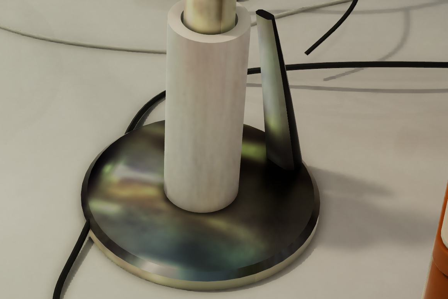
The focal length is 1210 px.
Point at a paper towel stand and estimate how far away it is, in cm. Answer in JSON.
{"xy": [173, 236], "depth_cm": 90.1}
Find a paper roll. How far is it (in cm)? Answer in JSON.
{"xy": [202, 115], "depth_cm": 85.7}
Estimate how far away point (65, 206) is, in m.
0.943
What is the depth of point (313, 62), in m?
1.097
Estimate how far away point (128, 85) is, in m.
1.062
